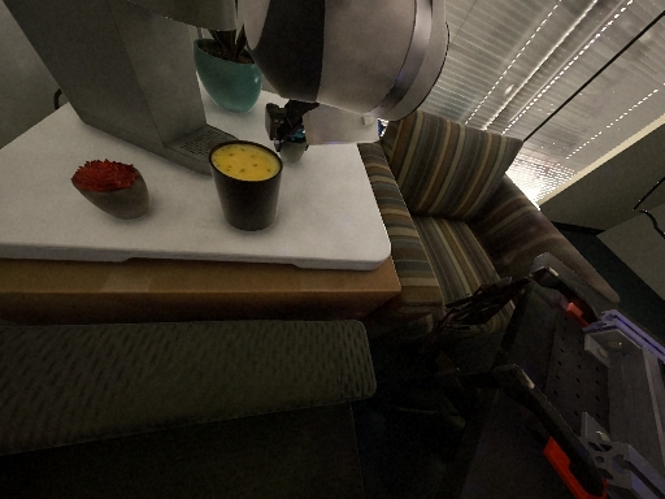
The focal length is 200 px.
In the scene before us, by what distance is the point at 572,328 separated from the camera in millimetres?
313

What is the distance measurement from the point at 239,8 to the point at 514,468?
1.321m

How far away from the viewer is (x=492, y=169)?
825 mm

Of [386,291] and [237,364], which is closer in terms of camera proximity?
[237,364]

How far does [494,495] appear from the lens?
0.584 feet

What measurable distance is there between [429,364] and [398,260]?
777 millimetres

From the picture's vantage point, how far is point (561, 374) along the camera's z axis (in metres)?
0.257

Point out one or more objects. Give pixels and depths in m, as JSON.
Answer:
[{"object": "red succulent", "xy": [96, 182], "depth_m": 0.224}, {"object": "candle", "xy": [260, 166], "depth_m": 0.267}]

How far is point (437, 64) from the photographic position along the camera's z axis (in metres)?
0.177

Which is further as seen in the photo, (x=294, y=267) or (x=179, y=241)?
(x=294, y=267)

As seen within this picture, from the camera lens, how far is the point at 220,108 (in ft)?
1.613

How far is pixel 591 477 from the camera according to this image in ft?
0.578

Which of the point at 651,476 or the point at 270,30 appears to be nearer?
the point at 270,30

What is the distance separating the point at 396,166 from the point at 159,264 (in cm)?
74.1

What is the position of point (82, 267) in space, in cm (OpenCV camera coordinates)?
(-33.1, 2.3, 26.2)

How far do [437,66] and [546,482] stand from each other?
41.2 cm

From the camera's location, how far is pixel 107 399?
211 millimetres

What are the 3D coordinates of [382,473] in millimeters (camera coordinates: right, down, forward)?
(179, 803, 709)
